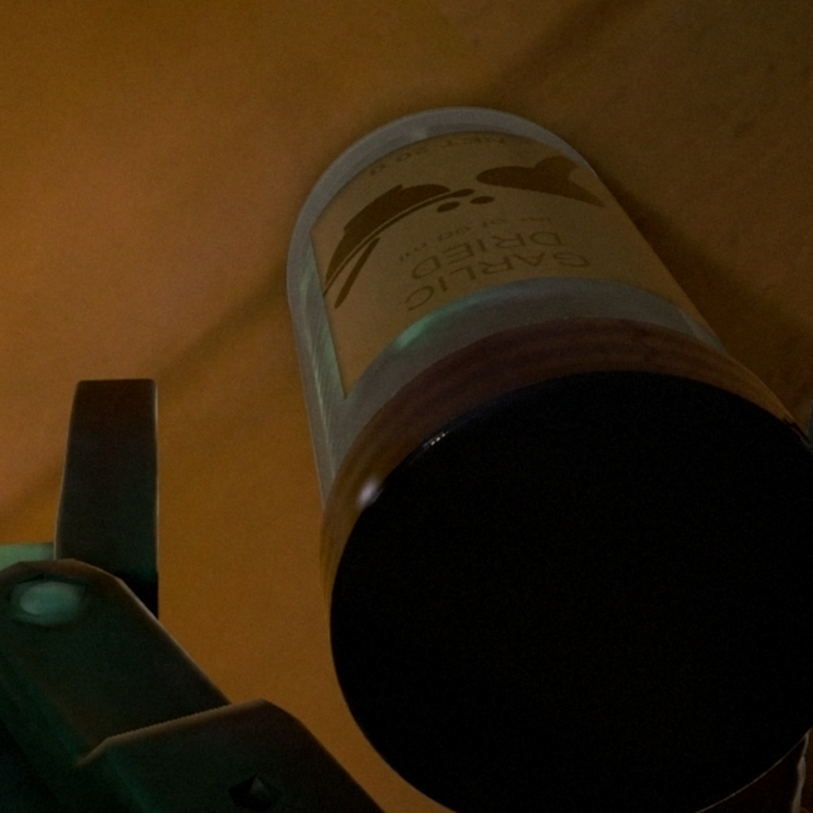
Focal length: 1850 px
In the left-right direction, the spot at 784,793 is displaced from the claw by 2.2 inches to the right.
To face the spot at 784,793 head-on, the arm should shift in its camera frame down.
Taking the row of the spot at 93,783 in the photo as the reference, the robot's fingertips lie above it.
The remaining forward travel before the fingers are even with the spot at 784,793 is 2.0 inches.
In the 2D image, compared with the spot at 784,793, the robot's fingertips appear higher.
